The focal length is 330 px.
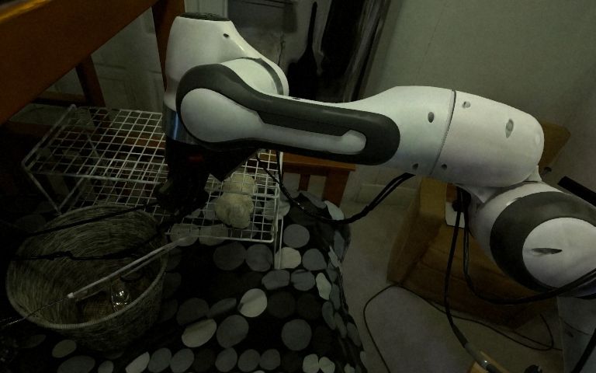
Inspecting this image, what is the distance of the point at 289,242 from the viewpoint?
1095 mm

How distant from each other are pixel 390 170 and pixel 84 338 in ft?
6.402

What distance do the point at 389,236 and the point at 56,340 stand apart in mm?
1863

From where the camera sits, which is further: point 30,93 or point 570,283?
point 30,93

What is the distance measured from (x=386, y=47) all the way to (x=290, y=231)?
1133mm

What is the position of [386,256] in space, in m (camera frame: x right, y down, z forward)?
(0.560, 0.438, 2.096)

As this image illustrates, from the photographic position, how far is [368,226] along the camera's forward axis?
2.264 meters

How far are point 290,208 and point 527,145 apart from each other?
880 millimetres

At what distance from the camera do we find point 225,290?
0.931m

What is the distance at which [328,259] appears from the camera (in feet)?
3.612

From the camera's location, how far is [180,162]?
527mm

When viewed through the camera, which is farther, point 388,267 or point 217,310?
point 388,267

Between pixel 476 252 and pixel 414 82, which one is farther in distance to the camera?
pixel 414 82

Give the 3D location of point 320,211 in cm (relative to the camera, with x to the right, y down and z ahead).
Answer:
(8.4, 9.3, 122.2)

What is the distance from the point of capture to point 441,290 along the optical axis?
177.8 centimetres

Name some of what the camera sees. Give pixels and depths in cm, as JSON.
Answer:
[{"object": "white clothes hanger", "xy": [180, 241], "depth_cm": 62.0}, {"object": "white wire rack", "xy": [208, 236], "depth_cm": 87.4}, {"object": "wire shelf", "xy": [54, 137], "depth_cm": 78.5}, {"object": "armchair", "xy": [419, 281], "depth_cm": 180.6}, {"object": "white stuffed animal", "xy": [233, 209], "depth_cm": 85.7}]

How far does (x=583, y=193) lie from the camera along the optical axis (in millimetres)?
811

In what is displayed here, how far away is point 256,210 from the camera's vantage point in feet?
3.671
